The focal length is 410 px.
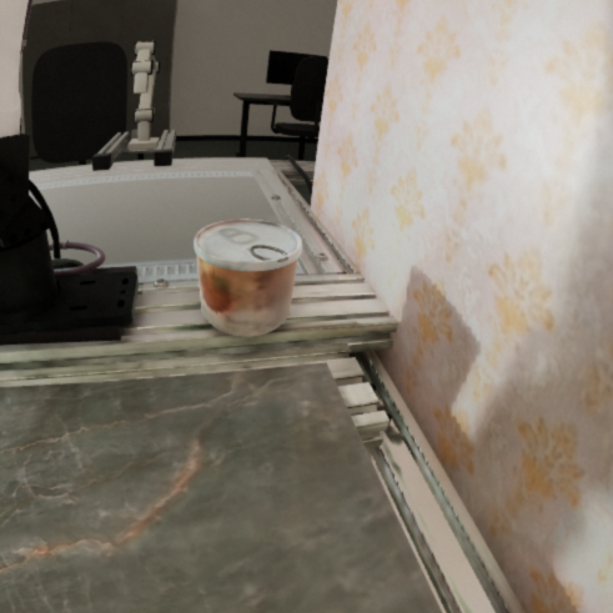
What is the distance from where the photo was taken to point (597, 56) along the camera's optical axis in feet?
0.430

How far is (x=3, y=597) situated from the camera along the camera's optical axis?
0.118 metres

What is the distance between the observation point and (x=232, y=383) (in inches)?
10.31

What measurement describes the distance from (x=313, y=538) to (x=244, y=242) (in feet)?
0.670

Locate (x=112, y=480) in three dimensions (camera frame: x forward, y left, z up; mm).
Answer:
(188, 104, -91)

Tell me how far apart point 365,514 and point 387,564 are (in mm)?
30

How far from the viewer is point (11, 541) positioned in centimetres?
14.3

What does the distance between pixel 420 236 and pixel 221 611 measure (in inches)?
10.95

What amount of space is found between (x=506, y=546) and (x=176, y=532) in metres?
0.202

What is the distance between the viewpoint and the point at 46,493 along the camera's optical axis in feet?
0.563

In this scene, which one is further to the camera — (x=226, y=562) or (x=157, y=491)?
(x=157, y=491)

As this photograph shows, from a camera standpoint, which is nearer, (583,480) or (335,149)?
(583,480)

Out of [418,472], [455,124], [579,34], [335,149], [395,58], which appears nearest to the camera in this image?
[579,34]

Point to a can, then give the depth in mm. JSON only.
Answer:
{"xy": [241, 289], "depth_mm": 278}

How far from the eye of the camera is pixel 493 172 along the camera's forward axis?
21.7cm

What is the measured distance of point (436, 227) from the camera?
0.283 meters

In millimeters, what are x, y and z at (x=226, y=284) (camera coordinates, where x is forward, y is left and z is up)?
(277, 55, 16)

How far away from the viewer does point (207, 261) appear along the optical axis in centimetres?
27.3
